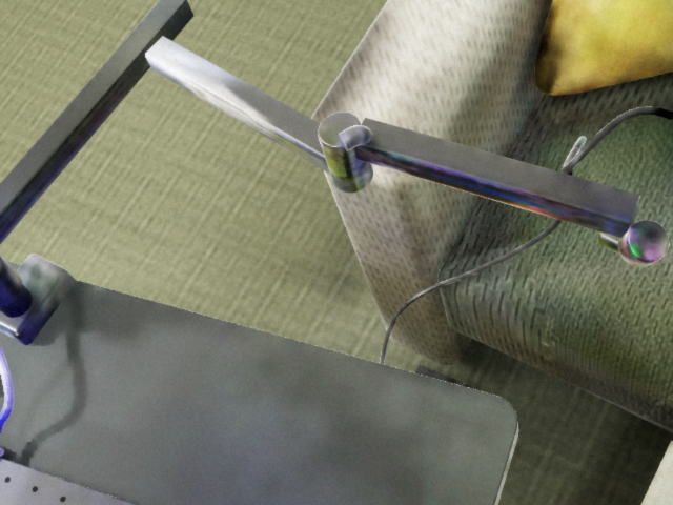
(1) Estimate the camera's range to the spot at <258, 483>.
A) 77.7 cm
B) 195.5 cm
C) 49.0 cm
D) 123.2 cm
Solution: A
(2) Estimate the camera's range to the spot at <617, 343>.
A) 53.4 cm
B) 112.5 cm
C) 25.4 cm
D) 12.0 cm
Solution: B
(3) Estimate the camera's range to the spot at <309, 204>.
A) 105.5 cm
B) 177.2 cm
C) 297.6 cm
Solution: B
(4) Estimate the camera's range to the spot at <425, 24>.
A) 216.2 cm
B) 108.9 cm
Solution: B
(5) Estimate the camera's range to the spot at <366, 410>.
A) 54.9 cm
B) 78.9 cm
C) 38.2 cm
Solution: B
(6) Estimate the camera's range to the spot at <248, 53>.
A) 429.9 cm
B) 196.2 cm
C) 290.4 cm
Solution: B
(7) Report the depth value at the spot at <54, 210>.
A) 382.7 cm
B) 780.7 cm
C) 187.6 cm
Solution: C
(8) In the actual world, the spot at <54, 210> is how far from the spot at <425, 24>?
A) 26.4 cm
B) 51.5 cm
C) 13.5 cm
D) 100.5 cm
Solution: D
